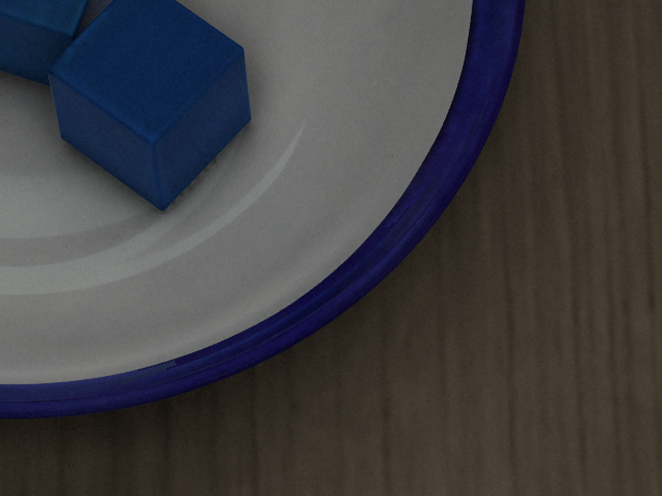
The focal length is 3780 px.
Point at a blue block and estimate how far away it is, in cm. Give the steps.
Pixel: (137, 125)
Edge pixels: (85, 28), (217, 154)
Span in the image = √((217 - 85)² + (154 - 28)²) = 182 px
Real span ≈ 2.7 cm
Distance from the camera = focal length × real span / span in the image = 3780 × 2.7 / 182 = 56.1 cm
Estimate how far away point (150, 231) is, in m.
0.528
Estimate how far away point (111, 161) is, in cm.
52.8
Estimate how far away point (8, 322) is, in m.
0.520
